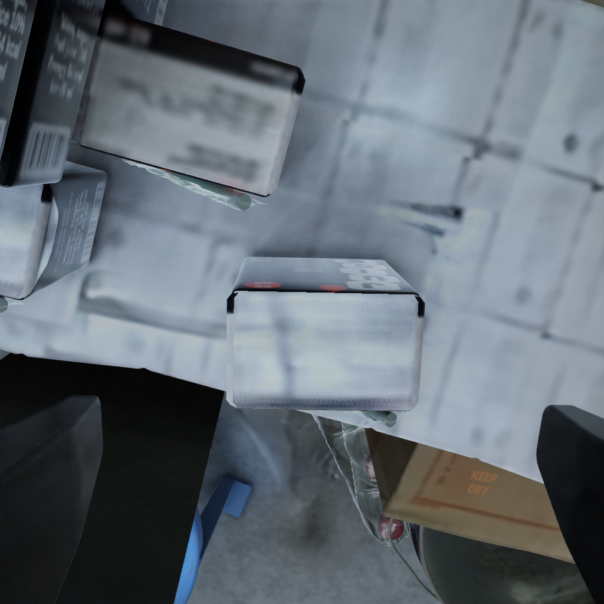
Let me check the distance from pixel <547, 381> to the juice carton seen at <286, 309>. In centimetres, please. 11.6 centimetres.
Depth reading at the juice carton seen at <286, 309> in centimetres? 17.4 centimetres.
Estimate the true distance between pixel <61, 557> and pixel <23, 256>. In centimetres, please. 9.6 centimetres.
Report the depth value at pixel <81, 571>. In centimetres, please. 25.5 centimetres.
